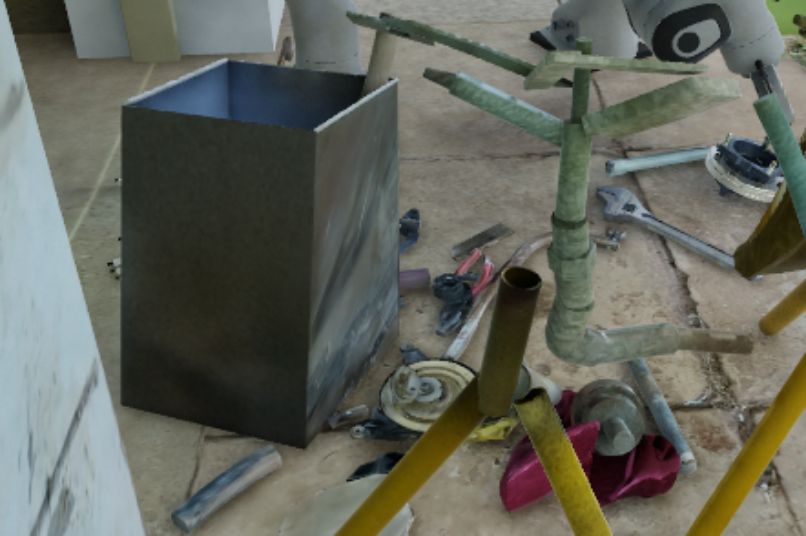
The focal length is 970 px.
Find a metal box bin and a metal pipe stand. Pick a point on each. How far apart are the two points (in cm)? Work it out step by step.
Metal box bin: pixel (299, 236), depth ≈ 98.9 cm
Metal pipe stand: pixel (575, 283), depth ≈ 67.2 cm
Gap in the image plane ≈ 24.9 cm
Depth gap = 98.9 − 67.2 = 31.7 cm
Straight-line distance = √(gap in the image plane² + depth gap²) = √(24.9² + 31.7²) = 40.3 cm
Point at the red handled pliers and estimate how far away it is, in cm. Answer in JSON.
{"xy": [451, 321], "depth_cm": 127.0}
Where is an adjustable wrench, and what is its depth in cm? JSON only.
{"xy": [628, 214], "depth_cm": 147.3}
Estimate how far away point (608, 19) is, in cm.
191.6
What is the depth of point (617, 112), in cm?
60.4
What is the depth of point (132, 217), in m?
1.05
